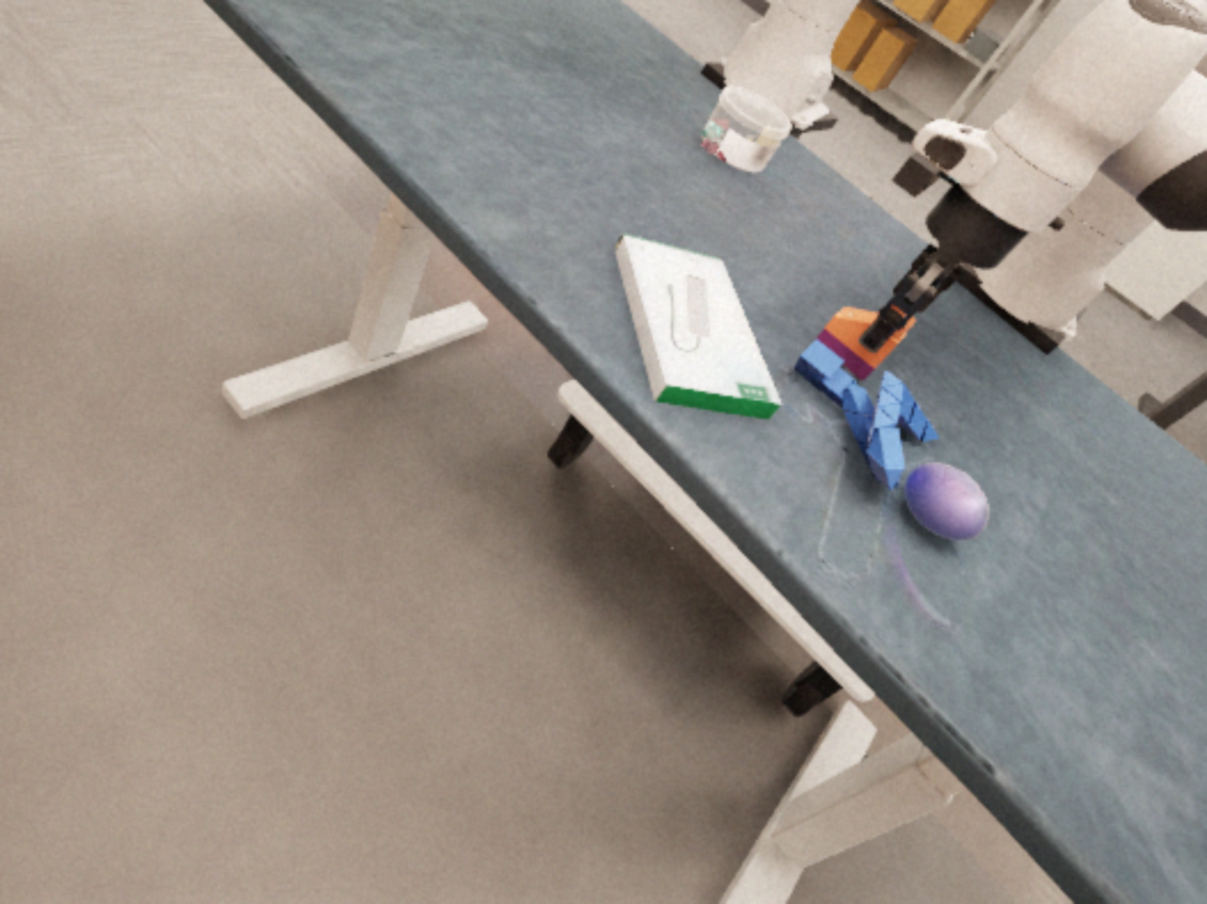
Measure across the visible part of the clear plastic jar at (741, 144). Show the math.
True span ≈ 9.3 cm
Edges: (707, 123), (766, 160)
Span in the image = sqrt((766 - 707)^2 + (160 - 123)^2) = 70 px
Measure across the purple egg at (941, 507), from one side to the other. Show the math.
True span ≈ 5.4 cm
Edges: (923, 526), (970, 478)
Span in the image = sqrt((970 - 923)^2 + (526 - 478)^2) = 67 px
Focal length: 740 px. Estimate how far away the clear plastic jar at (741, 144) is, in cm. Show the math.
Distance = focal length * true span / span in the image = 740 * 9.3 / 70 = 98.3 cm
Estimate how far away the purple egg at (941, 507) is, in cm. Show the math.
Distance = focal length * true span / span in the image = 740 * 5.4 / 67 = 59.6 cm
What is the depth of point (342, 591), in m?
1.137
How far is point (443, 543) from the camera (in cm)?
126.4
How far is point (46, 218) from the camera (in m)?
1.387
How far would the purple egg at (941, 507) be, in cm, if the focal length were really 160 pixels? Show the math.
Distance = focal length * true span / span in the image = 160 * 5.4 / 67 = 12.9 cm
